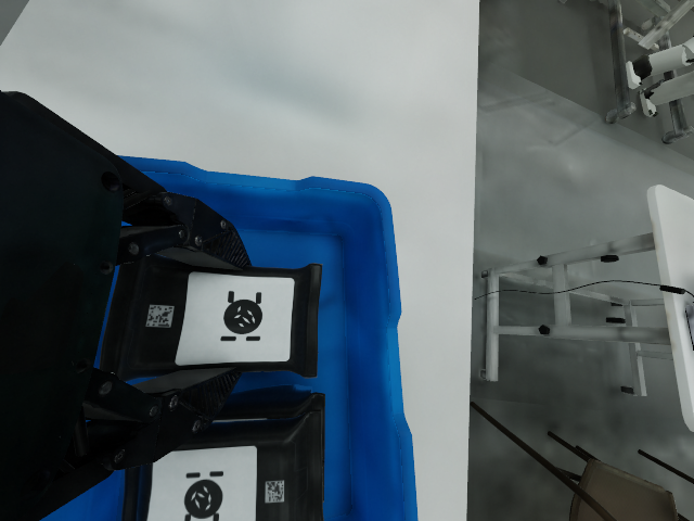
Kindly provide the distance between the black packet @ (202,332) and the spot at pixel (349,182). 158 mm
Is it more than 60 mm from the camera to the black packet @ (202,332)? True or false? true
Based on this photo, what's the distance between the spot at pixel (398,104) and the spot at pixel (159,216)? 409 mm
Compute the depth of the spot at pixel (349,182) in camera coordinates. 226 mm
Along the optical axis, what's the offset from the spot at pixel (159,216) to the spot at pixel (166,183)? 82 mm
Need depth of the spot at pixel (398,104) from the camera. 411 mm
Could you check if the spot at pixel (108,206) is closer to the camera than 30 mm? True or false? false
